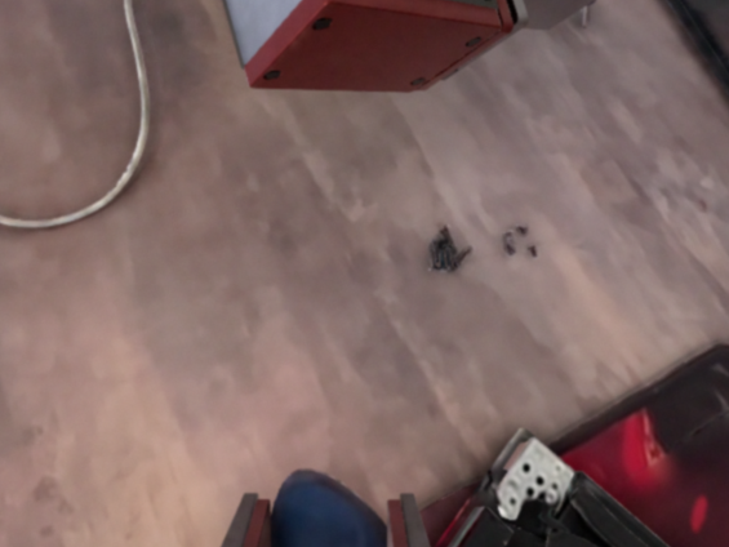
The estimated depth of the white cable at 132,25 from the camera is 25.6 centimeters.
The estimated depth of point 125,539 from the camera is 18.9 centimeters.
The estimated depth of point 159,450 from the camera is 20.1 centimeters.
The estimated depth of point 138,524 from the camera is 19.1 centimeters.
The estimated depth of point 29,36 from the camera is 26.5 centimeters.
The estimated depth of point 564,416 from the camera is 23.1 centimeters.
